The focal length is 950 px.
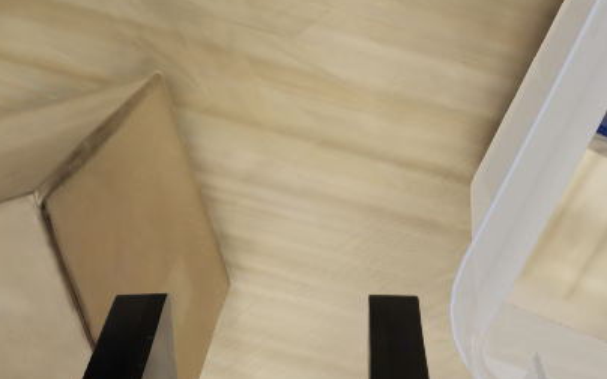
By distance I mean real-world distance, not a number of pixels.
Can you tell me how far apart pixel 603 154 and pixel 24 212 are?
18.3 cm

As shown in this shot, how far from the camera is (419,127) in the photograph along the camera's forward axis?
0.420 meters

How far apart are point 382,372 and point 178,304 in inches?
10.09

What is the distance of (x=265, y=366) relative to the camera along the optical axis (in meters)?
0.465

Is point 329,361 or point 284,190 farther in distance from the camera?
point 329,361

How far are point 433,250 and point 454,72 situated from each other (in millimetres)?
84

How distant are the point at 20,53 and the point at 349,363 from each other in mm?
209

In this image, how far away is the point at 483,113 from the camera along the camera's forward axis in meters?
0.416

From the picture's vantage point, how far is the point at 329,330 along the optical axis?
1.497 feet

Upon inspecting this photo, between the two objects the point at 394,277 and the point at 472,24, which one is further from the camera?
the point at 394,277

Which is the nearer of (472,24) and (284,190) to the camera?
(472,24)

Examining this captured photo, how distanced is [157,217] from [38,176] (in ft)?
0.276

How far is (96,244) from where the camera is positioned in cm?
30.1

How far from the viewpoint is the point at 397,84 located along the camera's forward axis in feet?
1.358

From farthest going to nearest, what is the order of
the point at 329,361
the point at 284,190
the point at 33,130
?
1. the point at 329,361
2. the point at 284,190
3. the point at 33,130

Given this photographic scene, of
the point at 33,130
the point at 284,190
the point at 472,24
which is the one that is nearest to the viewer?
the point at 33,130

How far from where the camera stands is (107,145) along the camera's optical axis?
12.84 inches

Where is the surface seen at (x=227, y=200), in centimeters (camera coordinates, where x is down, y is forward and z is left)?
(0.5, 43.7, 3.5)

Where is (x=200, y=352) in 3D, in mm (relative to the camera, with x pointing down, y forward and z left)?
(64, 380, 40)

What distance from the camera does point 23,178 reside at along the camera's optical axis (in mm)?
286

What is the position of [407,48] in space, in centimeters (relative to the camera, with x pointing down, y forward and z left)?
(-6.1, 40.8, -4.5)

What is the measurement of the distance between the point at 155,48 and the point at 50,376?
0.174 m

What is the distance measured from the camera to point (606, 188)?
1.026 ft
